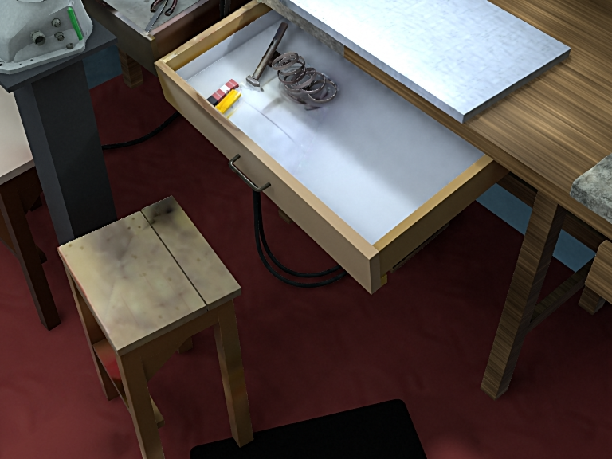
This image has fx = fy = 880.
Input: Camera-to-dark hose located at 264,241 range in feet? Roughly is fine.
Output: 8 ft
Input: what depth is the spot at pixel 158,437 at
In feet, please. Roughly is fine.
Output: 6 ft
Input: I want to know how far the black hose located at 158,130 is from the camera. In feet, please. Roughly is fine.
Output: 9 ft
